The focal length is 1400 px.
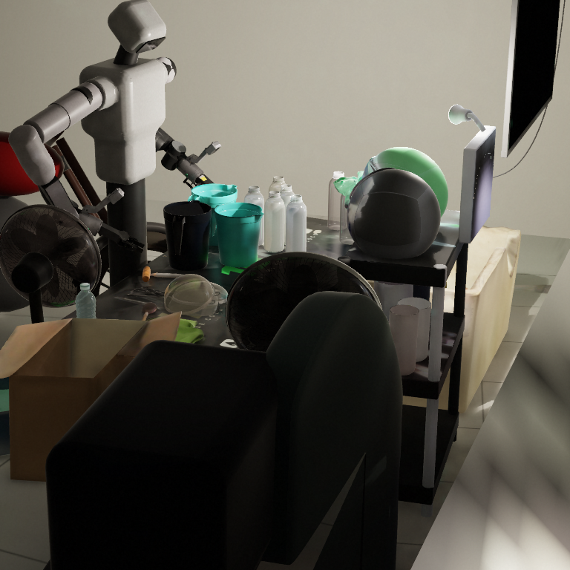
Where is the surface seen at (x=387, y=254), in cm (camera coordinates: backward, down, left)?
(-412.2, -8.8, -30.0)

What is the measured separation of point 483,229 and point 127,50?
1833mm

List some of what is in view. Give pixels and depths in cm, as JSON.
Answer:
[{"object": "black plastic pitcher", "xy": [191, 229], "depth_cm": 442.2}, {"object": "standing electric fan", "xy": [57, 269], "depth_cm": 413.8}, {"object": "filled translucent bottle", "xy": [272, 217], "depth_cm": 461.1}, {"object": "teal pitcher", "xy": [232, 220], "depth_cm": 444.4}, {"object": "strainer", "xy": [181, 292], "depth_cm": 411.9}]

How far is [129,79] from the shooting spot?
14.451 ft

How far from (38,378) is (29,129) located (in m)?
1.152

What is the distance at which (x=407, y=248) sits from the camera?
4.097 m

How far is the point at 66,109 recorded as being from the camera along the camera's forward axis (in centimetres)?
422.8

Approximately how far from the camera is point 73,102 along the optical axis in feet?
13.969

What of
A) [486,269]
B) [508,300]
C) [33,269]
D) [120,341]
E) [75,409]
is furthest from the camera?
[508,300]

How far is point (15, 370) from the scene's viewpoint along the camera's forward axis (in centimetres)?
322.7

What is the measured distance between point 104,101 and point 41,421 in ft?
4.732

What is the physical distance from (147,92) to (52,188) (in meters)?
0.489

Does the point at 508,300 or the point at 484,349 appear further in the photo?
the point at 508,300

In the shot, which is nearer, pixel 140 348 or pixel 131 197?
pixel 140 348

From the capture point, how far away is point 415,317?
416.7 centimetres

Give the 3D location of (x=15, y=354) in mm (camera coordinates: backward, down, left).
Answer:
(-3274, 162, 629)

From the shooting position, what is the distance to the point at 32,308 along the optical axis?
4.156 meters

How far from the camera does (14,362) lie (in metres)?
3.246
